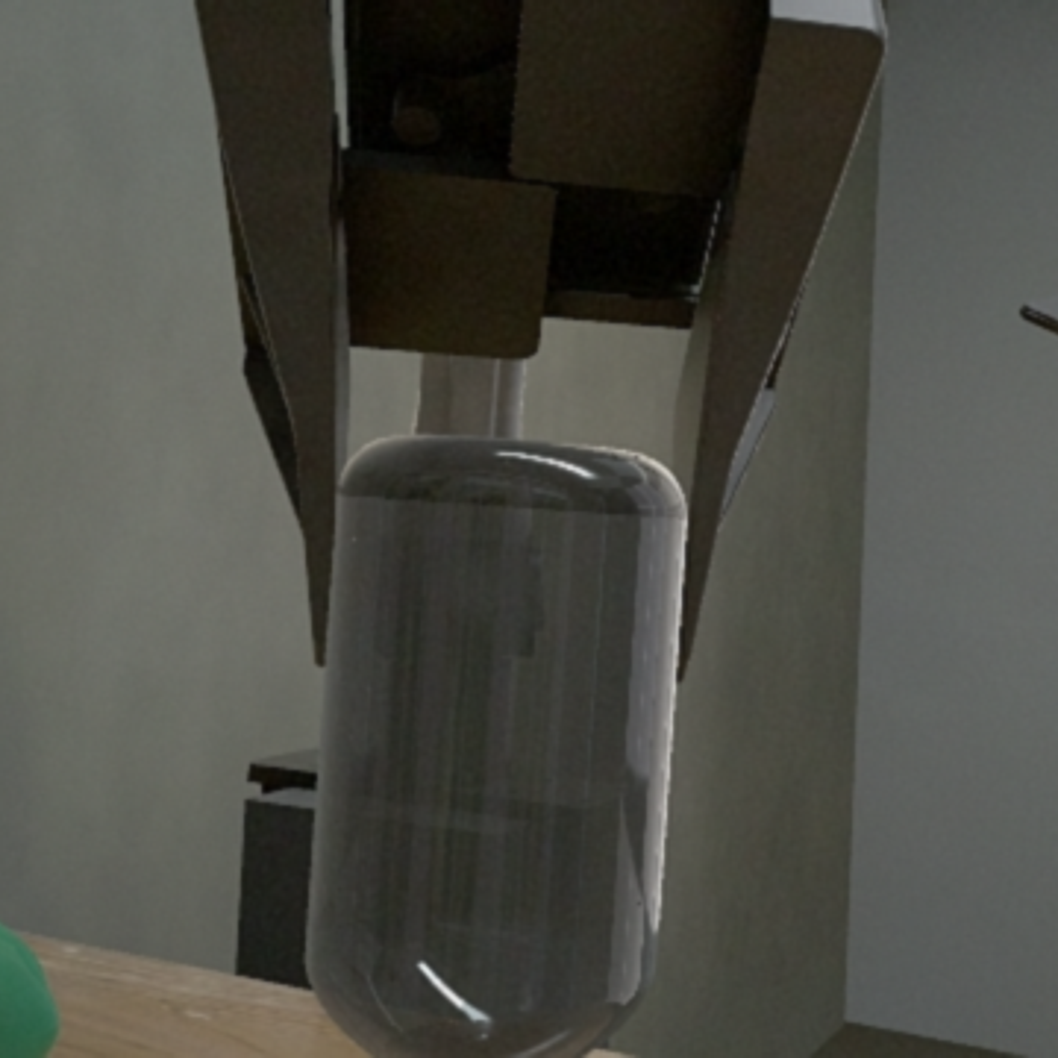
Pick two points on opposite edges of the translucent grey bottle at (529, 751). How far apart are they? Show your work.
Actual size ~ 6.0 cm
Endpoints: (320, 739), (669, 759)
Size in pixels = sqrt((669 - 320)**2 + (759 - 739)**2) = 350 px
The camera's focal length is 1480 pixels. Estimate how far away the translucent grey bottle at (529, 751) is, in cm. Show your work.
Distance from the camera = focal length * actual size / size in pixels = 1480 * 6.0 / 350 = 25.4 cm
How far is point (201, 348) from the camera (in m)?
1.280
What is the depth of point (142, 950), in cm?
123.9
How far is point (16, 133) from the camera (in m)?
1.095
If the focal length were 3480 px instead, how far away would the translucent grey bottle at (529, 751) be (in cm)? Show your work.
Distance from the camera = focal length * actual size / size in pixels = 3480 * 6.0 / 350 = 59.7 cm
